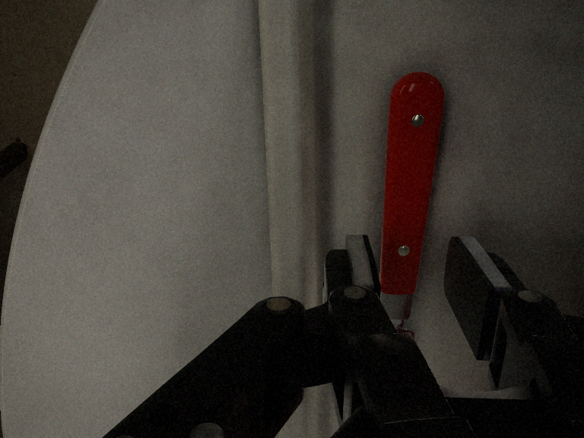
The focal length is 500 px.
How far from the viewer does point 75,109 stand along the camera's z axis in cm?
19.5

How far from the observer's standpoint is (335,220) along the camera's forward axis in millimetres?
202

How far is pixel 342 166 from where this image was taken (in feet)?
0.635

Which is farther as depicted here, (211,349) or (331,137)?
(331,137)

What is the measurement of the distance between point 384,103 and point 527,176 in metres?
0.063

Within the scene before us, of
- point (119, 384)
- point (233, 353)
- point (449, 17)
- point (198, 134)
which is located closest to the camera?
point (233, 353)

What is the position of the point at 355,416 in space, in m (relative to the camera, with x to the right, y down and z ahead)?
(0.011, 0.034, 0.087)

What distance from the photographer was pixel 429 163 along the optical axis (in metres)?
0.183

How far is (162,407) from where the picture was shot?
8.8cm

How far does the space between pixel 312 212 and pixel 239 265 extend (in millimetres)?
47

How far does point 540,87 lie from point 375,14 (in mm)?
65

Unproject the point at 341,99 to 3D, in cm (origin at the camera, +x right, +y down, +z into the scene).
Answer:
(1.8, -4.4, 18.4)

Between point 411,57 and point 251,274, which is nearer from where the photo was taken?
point 411,57

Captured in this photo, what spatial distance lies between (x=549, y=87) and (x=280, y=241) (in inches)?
4.37

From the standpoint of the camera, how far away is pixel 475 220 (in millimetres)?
200

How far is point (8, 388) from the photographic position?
0.247 m

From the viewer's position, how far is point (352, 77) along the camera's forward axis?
0.595 ft

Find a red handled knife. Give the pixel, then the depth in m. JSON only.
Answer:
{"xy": [401, 240], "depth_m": 0.194}
